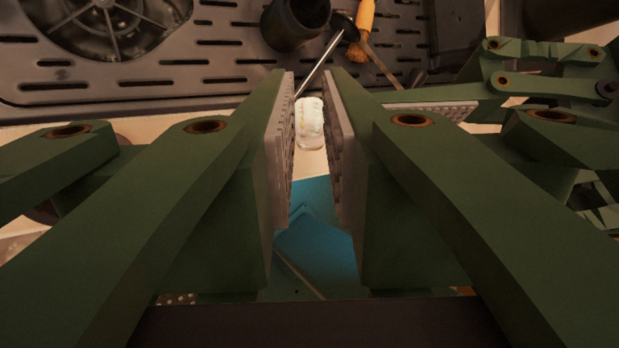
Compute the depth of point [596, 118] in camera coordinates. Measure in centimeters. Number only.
4.2
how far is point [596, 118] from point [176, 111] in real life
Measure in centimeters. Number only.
30.2
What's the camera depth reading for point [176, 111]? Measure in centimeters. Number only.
28.9
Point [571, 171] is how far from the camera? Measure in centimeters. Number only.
4.2
